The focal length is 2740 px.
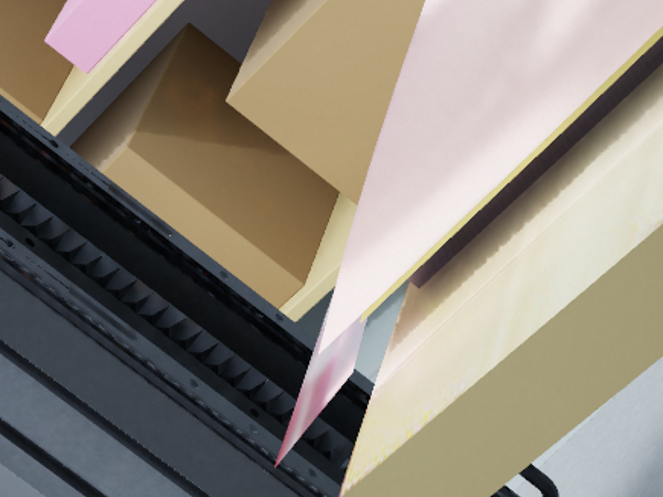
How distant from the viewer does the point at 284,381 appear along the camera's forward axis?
154.0 centimetres

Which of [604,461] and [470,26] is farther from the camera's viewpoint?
[604,461]

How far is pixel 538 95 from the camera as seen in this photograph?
28.03 inches

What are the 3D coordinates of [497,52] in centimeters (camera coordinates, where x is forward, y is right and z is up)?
(77.2, 4.7, 5.5)

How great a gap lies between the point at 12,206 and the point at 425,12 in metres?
0.594

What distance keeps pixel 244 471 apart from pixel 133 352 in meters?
0.087

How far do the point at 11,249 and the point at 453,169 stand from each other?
684 millimetres

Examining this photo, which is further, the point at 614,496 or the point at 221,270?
the point at 614,496

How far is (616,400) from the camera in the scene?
1771mm

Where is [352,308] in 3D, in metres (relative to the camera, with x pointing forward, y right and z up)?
(0.729, 0.006, -0.016)

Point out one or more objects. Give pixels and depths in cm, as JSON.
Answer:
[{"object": "pale pink sheet", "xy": [522, 43], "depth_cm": 75.7}]

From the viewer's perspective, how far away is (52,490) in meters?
1.481

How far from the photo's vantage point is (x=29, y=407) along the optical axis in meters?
1.458

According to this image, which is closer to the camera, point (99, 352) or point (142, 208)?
point (99, 352)

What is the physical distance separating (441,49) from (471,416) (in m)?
0.203

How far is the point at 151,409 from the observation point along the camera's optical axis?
4.646ft

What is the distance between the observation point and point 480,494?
66.6 centimetres

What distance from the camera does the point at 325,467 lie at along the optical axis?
1.528m
